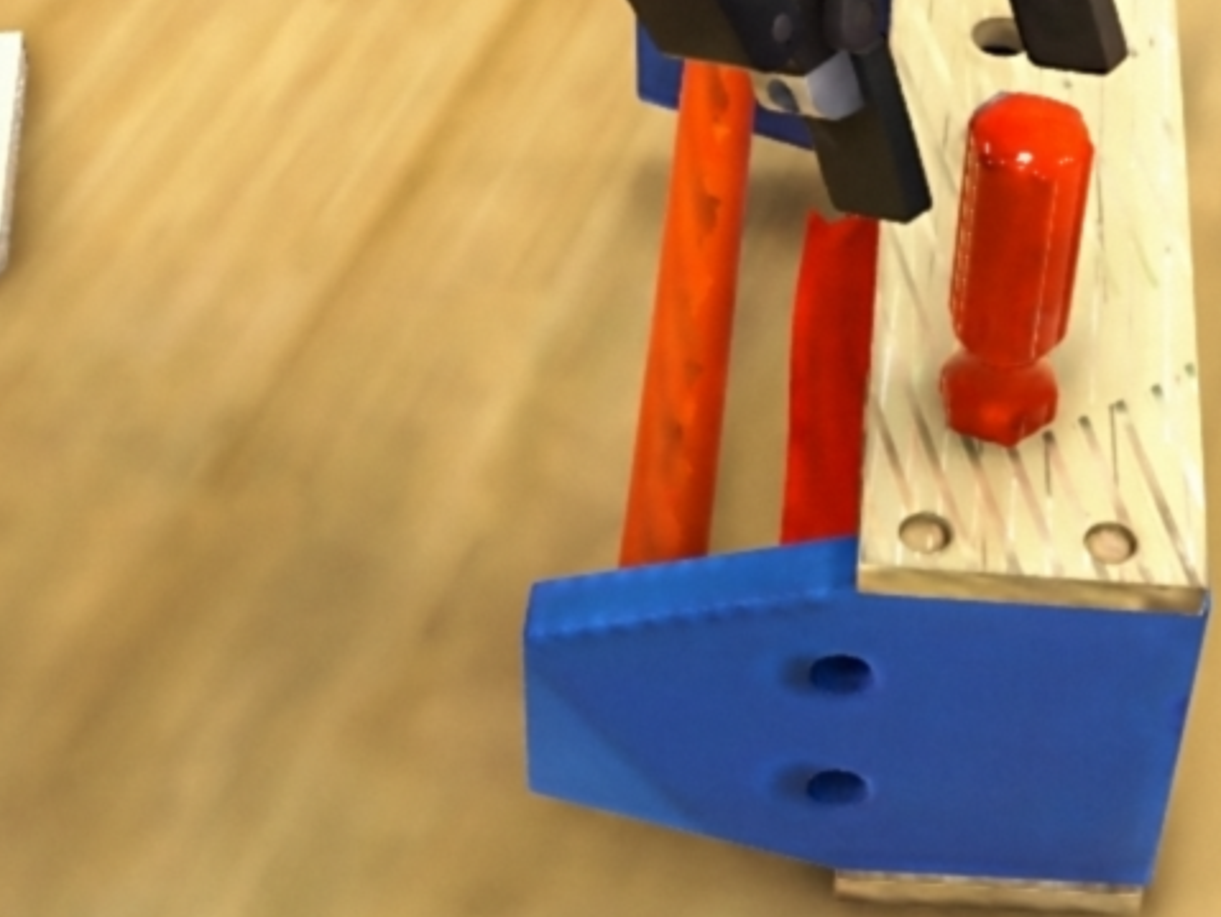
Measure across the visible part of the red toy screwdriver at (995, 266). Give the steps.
Real span ≈ 2.5 cm
Endpoints: (953, 260), (1075, 278)
Span in the image = √((1075 - 953)² + (278 - 260)²) = 123 px
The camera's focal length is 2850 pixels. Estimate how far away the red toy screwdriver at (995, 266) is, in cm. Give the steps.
Distance from the camera = focal length · real span / span in the image = 2850 · 2.5 / 123 = 57.9 cm
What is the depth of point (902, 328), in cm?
61.5
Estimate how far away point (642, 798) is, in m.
0.624
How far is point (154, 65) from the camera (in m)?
0.840
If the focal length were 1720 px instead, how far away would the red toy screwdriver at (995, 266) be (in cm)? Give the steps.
Distance from the camera = focal length · real span / span in the image = 1720 · 2.5 / 123 = 35.0 cm
